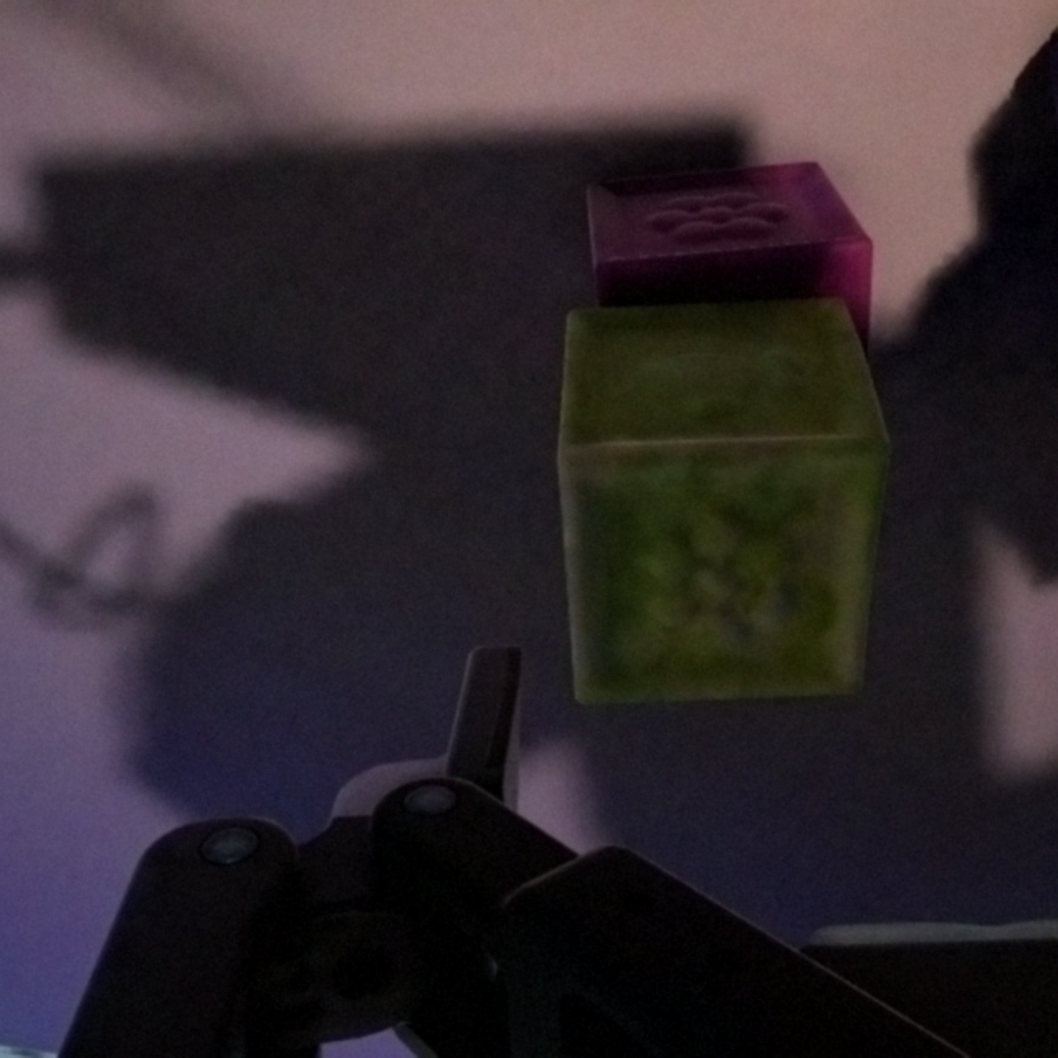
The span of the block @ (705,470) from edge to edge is 5.2 centimeters.
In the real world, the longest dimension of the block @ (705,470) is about 7.5 centimeters.
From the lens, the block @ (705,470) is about 18.2 centimeters away.
